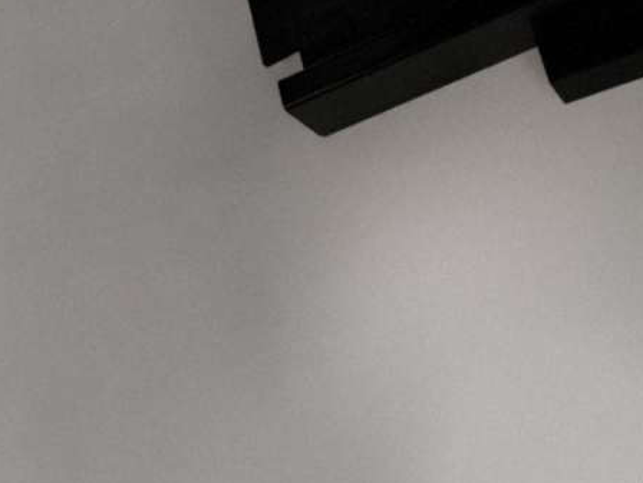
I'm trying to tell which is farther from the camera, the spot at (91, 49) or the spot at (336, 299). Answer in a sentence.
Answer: The spot at (91, 49) is the more distant one.
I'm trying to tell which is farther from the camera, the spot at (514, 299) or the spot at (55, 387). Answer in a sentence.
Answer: The spot at (55, 387) is the more distant one.
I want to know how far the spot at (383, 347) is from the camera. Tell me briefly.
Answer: Roughly 57.2cm.
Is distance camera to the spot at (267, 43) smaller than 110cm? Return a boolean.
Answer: true
